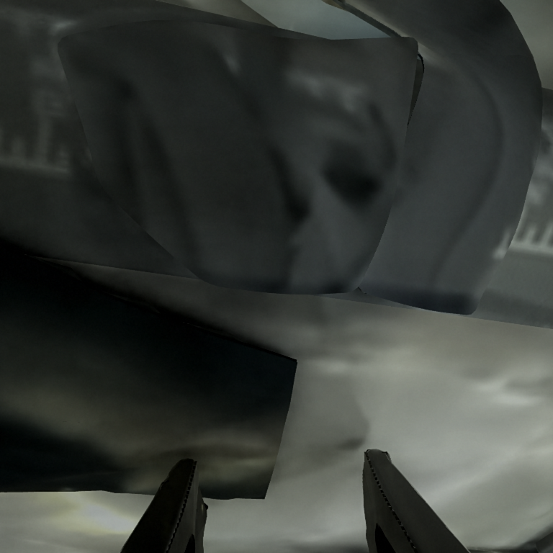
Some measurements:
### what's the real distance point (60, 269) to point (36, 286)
Measured in 3D, the distance from point (60, 269) to point (36, 286) is 4 mm.

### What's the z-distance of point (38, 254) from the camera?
In this image, the depth of point (38, 254) is roughly 65 mm.

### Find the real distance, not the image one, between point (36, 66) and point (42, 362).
Point (36, 66) and point (42, 362) are 46 mm apart.

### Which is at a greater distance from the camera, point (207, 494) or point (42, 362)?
Of point (207, 494) and point (42, 362), the one farther from the camera is point (207, 494).

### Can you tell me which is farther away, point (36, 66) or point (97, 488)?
Between point (36, 66) and point (97, 488), the object deeper in the scene is point (97, 488).

